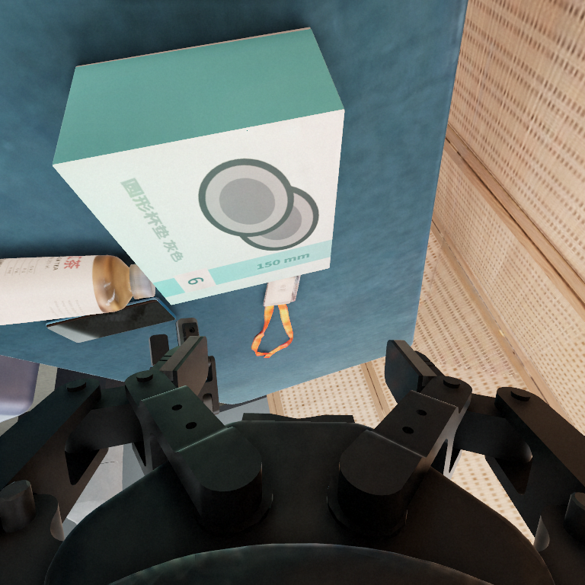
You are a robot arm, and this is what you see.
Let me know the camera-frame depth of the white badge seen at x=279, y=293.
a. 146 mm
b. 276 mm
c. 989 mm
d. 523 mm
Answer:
d. 523 mm
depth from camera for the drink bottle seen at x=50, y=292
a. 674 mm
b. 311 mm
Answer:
b. 311 mm
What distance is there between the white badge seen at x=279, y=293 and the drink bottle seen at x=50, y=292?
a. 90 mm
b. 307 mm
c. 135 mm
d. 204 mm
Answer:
b. 307 mm
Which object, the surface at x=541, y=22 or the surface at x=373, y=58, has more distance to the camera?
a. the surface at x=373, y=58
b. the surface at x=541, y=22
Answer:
b. the surface at x=541, y=22
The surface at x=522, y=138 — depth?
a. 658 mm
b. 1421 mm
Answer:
a. 658 mm
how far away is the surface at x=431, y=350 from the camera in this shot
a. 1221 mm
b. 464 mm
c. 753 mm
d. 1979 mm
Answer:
a. 1221 mm
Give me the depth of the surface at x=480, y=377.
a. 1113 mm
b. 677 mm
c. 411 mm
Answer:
a. 1113 mm
